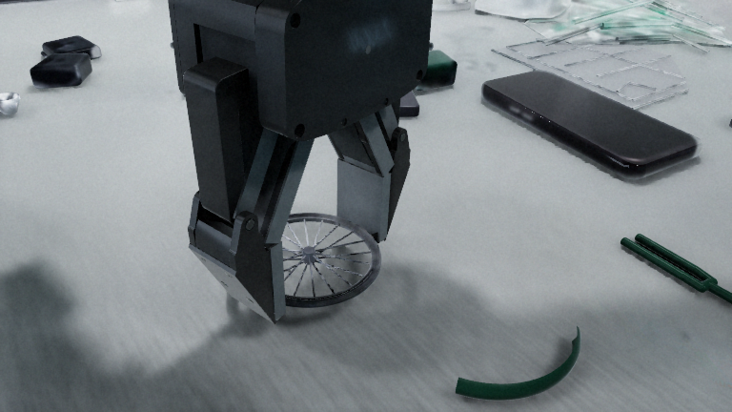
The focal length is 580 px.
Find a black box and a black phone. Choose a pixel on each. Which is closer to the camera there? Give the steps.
Black box: at (73, 64), depth ≈ 46.2 cm
Black phone: at (660, 143), depth ≈ 38.6 cm
Comparison: 38.6 < 46.2
Closer: black phone
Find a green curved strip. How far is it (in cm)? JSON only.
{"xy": [476, 393], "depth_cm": 21.3}
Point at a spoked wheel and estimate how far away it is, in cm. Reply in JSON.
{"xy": [366, 236], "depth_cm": 27.5}
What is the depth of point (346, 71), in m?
0.189
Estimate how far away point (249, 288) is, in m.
0.211
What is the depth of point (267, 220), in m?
0.209
